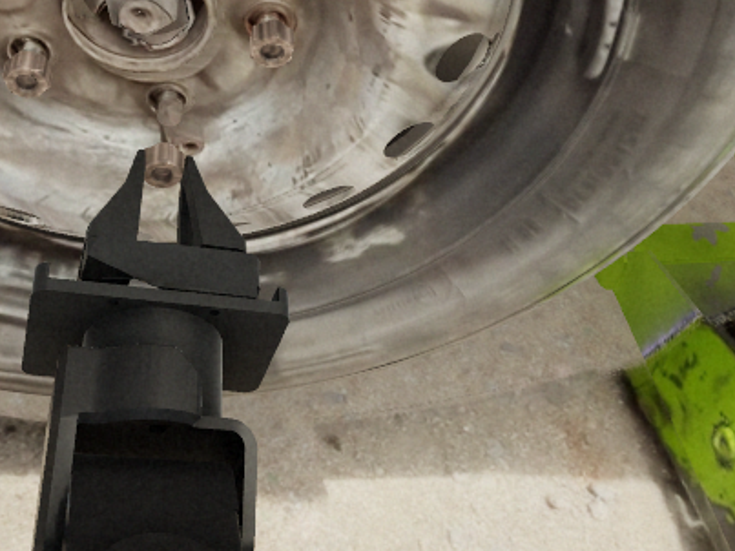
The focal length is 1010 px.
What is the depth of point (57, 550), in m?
0.335
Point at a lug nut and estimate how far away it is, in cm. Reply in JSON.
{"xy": [161, 174], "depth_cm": 48.3}
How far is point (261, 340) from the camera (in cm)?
41.7
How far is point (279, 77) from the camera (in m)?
0.508
